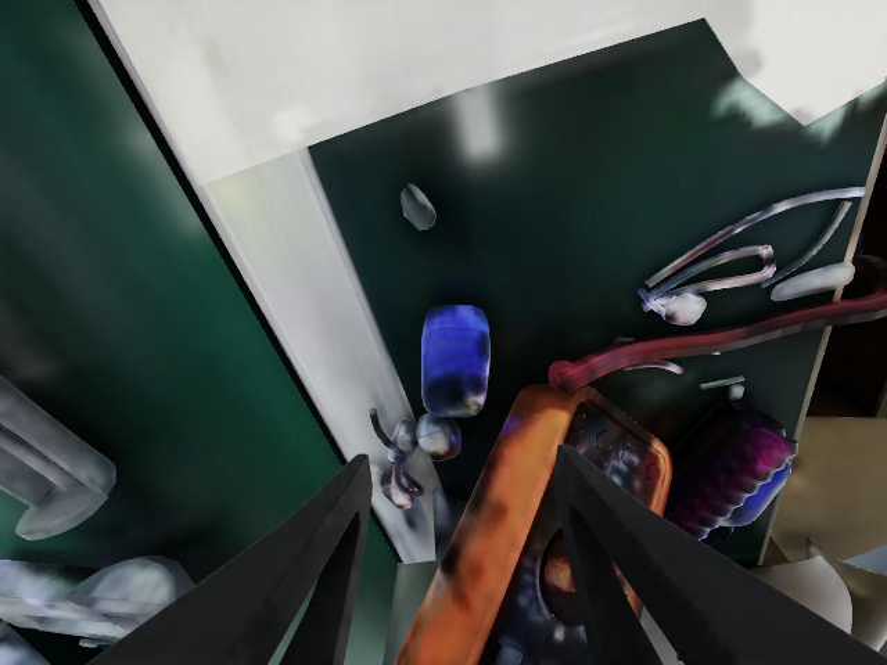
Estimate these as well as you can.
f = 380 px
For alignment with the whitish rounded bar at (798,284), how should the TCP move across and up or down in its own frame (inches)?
5.8 inches to the right and 1.1 inches up
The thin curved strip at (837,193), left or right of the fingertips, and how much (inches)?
5.7 inches to the right
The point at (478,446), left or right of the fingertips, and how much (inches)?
0.5 inches to the right
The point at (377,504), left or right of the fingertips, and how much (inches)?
2.1 inches to the left
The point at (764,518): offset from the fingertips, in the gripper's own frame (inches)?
8.2 inches to the right, 5.7 inches down and 4.0 inches forward
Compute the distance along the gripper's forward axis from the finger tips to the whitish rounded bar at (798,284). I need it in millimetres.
82 millimetres
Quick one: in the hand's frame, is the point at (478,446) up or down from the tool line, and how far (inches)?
3.2 inches down
